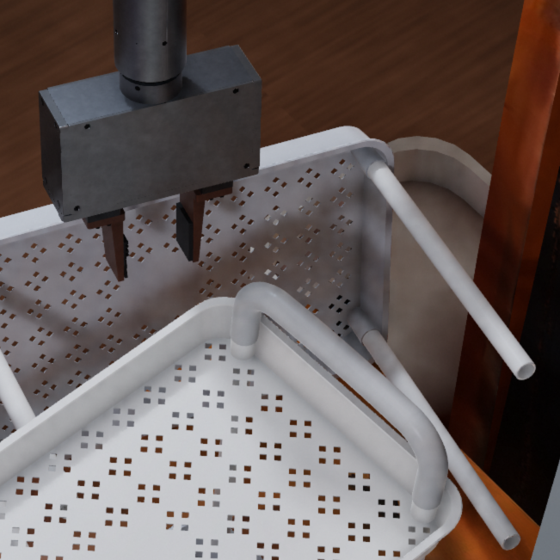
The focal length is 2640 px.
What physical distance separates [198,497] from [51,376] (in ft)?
1.153

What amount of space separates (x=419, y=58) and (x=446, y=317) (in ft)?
2.646

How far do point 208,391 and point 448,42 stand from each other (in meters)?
1.218

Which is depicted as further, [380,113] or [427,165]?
[380,113]

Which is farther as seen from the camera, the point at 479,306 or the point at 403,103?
the point at 403,103

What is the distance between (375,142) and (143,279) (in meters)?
0.208

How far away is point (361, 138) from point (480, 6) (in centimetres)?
131.7

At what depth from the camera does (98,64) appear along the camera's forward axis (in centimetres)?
317.3

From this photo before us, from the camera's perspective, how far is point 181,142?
1.781 metres

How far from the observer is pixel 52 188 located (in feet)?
5.870

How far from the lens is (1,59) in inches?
124.57

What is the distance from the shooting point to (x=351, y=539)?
205.0cm

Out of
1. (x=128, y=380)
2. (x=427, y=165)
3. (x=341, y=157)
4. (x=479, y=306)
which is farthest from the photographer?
(x=427, y=165)

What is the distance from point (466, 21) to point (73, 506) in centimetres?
165.9

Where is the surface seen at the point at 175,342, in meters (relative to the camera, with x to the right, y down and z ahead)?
(-0.071, 0.042, 1.784)

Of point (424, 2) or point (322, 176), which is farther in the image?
point (424, 2)

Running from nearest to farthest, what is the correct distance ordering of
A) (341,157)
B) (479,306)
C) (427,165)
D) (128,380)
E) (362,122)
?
1. (128,380)
2. (479,306)
3. (341,157)
4. (427,165)
5. (362,122)

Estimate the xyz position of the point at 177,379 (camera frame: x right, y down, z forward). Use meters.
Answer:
(-0.082, 0.080, 2.114)

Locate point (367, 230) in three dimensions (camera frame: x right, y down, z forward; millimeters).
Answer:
(69, -39, 2086)

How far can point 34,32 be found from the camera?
319.6 cm

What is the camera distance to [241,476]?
68.71 inches

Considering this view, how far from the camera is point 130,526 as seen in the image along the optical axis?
1.714m

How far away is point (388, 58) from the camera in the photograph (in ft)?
10.563
